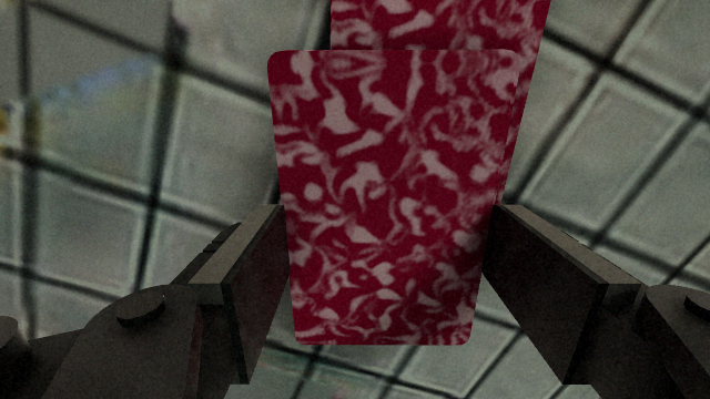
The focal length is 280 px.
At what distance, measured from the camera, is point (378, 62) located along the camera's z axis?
0.208 ft

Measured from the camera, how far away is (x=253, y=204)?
0.319ft

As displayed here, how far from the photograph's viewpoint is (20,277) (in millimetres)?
108

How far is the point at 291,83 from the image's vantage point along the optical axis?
65 mm

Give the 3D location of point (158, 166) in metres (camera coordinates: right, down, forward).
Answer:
(-0.065, -0.011, 0.092)

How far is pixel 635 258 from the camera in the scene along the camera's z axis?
10.6 centimetres

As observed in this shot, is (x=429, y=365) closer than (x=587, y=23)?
No

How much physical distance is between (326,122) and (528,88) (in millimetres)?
60

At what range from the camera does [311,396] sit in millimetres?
133

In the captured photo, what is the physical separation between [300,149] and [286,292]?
0.215ft

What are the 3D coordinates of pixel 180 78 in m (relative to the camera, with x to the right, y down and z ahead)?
(-0.052, -0.036, 0.083)

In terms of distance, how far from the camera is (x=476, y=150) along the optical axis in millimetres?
70

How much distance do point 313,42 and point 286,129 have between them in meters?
0.03

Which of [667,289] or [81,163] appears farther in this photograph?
[81,163]

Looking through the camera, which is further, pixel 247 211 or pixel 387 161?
pixel 247 211

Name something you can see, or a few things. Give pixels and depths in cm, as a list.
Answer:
- crimson patterned slab [418,157]: 7.1 cm

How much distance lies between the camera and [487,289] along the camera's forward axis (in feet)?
0.36

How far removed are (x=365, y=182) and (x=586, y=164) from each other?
0.08 meters
